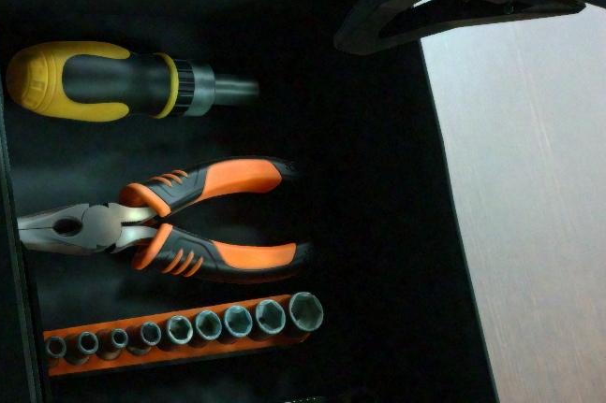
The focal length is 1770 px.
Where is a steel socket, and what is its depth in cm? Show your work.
Location: (263, 328)
Edge pixels: (256, 303), (270, 335)
Size in pixels = sqrt((270 - 256)^2 + (335 - 303)^2) = 35 px
True size: about 1.3 cm
Distance = focal length * true size / size in pixels = 1770 * 1.3 / 35 = 65.7 cm
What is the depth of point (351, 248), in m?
0.717
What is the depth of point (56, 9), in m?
0.692
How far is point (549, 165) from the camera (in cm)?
80.7
